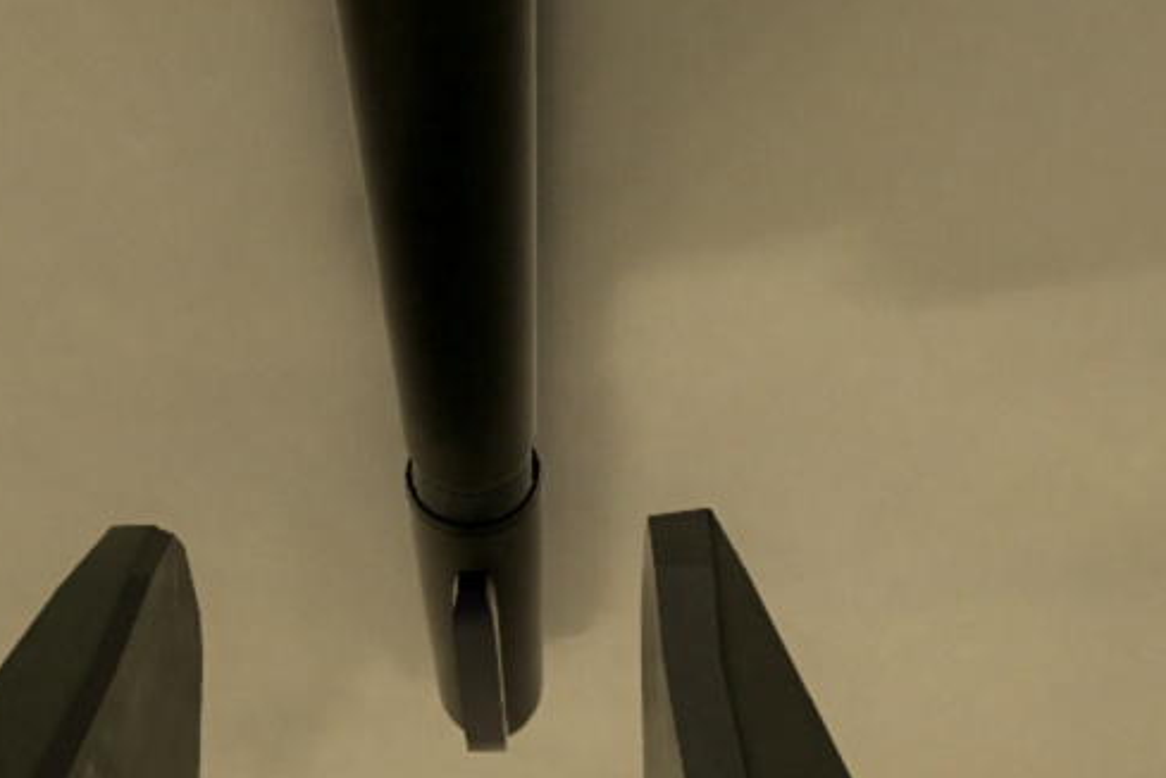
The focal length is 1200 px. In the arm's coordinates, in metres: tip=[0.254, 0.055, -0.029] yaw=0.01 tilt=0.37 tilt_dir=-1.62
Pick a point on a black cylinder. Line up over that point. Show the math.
Black cylinder: at (487, 571)
Spot straight below the gripper: (445, 504)
Offset right in the image ~ 0.003 m
Offset up in the image ~ -0.009 m
Image right, in the arm's axes = (cos(yaw), sin(yaw)) = (cos(0.01), sin(0.01)) = (1.000, 0.010)
Image up, in the arm's axes = (-sin(yaw), cos(yaw)) = (-0.010, 1.000)
Move = offset right * image right + offset up * image up = 0.003 * (1.000, 0.010) + (-0.009) * (-0.010, 1.000) = (0.003, -0.009) m
Target = tip + move = (0.254, 0.055) + (0.003, -0.009) = (0.257, 0.046) m
Distance to move = sqrt(0.003**2 + (-0.009)**2) = 0.009 m
Lined up before the move (within 0.02 m)? 0.009 < 0.02, so yes
